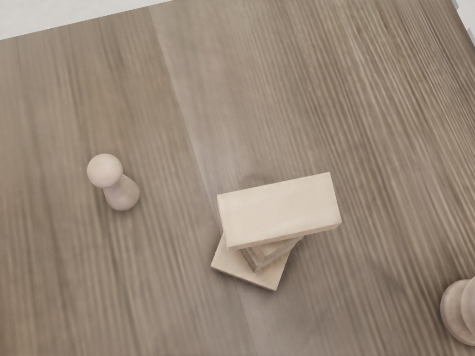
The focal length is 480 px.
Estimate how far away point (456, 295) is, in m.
0.311
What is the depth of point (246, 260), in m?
0.315
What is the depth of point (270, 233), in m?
0.248
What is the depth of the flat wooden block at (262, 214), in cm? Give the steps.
Actual size: about 6.2 cm
Edges: (221, 223), (336, 199)
Apparent size = sqrt((336 - 221)^2 + (223 - 199)^2) = 117 px
Depth = focal length * actual size / apparent size = 480 * 6.2 / 117 = 25.4 cm
